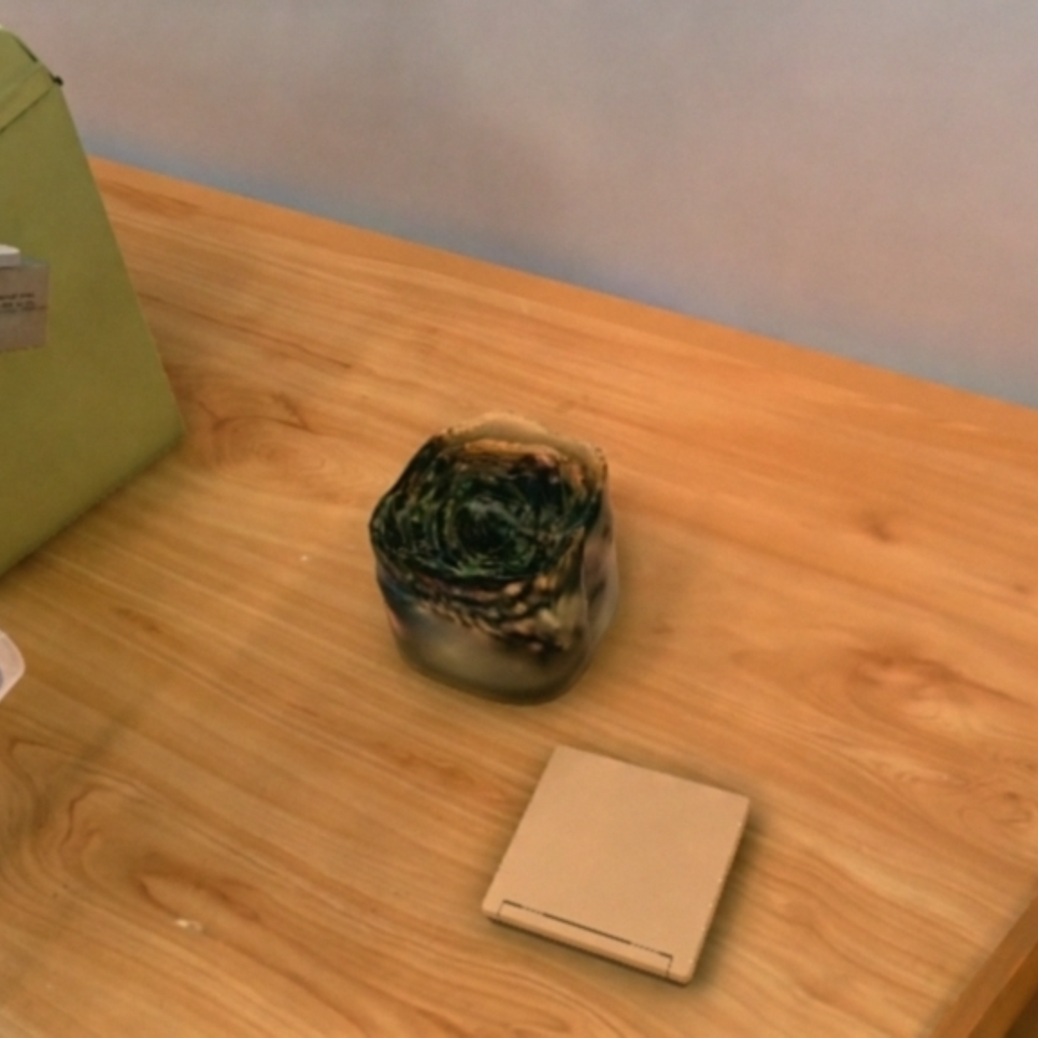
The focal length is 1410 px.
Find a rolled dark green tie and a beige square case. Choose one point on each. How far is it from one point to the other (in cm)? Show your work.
Rolled dark green tie: at (507, 599), depth: about 46.2 cm
Beige square case: at (617, 891), depth: about 43.4 cm
Difference across the image: about 9.4 cm
Depth difference = 46.2 - 43.4 = 2.8 cm
Distance = sqrt(difference across the image^2 + depth difference^2) = sqrt(9.4^2 + 2.8^2) = 9.8 cm
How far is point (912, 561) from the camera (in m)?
0.525
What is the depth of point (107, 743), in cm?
52.0
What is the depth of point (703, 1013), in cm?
41.5
